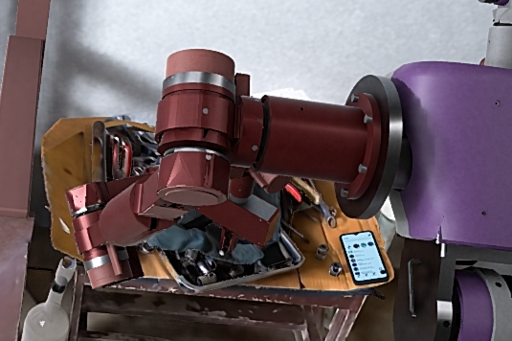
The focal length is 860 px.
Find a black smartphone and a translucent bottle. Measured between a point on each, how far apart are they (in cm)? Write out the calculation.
Black smartphone: at (365, 251), depth ≈ 194.5 cm
Translucent bottle: at (54, 334), depth ≈ 192.6 cm
Gap across the image ≈ 72.4 cm
Depth gap = 194.5 − 192.6 = 1.9 cm
Distance = √(gap across the image² + depth gap²) = √(72.4² + 1.9²) = 72.4 cm
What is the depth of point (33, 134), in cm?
170.9
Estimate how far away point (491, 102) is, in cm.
97.9
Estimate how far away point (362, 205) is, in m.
1.01
